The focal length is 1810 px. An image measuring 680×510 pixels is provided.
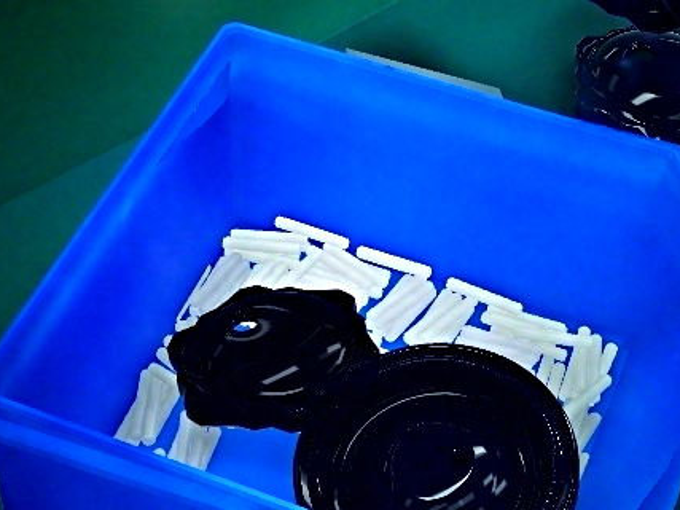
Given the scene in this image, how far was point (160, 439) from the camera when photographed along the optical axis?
1.341 feet

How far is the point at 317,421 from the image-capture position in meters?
0.400

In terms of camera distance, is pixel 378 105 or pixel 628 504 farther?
pixel 378 105

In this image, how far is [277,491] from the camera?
15.78 inches

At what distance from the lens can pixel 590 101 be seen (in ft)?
1.578

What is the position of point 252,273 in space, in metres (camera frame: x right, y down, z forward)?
(-0.021, 0.004, 0.439)

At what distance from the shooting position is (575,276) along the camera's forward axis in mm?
423

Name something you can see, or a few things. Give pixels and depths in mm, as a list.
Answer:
- black scalloped disc (239, 383): 392 mm
- white pin (303, 271): 433 mm

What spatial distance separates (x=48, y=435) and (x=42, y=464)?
0.011 metres

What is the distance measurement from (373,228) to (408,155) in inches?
1.12

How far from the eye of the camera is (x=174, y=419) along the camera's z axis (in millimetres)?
412

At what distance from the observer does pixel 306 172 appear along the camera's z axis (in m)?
0.430

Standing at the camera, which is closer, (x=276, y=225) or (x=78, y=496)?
(x=78, y=496)

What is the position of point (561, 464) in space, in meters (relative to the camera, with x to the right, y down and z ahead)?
(0.047, 0.045, 0.388)

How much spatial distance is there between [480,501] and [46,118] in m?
0.195

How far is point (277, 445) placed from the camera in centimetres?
40.9

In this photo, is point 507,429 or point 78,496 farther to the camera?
point 507,429

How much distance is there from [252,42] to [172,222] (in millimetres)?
44
